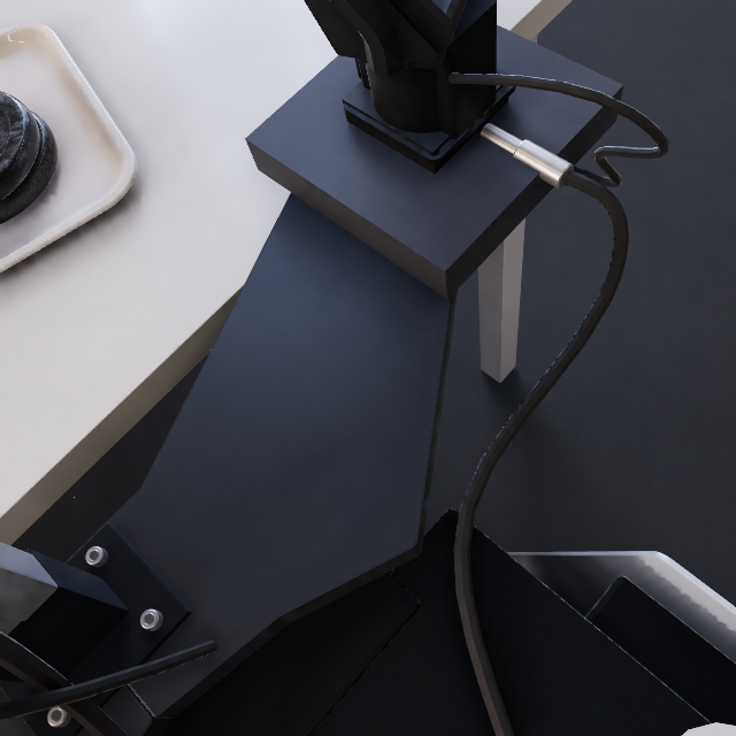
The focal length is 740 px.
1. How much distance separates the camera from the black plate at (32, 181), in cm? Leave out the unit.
44.5
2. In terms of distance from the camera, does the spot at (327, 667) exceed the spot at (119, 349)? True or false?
False
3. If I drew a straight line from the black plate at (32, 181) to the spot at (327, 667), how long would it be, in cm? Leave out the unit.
32.8
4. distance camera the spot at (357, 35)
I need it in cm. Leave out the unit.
30.0
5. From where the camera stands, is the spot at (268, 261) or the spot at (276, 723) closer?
spot at (276, 723)
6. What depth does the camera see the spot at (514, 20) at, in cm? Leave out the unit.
46.9
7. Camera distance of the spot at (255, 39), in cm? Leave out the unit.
49.7
